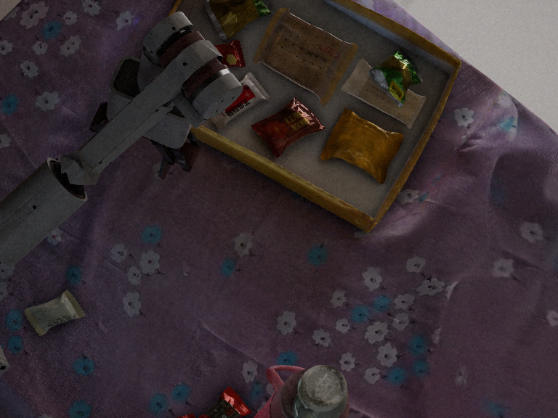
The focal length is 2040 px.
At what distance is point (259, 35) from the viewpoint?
232.5cm

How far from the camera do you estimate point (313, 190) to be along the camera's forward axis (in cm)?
224.4

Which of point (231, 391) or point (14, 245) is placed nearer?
point (14, 245)

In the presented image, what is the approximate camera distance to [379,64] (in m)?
2.341

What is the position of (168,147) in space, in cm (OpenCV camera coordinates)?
(-11.1, -6.2, 206.0)

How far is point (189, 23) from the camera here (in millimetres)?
1852

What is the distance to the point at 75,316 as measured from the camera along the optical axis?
7.112 feet

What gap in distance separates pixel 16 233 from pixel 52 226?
0.034 meters

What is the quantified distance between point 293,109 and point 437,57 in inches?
7.20

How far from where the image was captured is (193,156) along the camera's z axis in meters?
2.097

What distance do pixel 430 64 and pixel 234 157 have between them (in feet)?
0.861

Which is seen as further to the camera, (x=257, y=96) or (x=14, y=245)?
(x=257, y=96)

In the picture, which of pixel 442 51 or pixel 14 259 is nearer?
pixel 14 259

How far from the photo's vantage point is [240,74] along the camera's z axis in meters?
2.306

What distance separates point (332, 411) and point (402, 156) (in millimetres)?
403

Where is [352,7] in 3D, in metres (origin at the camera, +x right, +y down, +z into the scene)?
(0.083, -0.229, 2.324)

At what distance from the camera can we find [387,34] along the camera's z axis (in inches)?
92.28
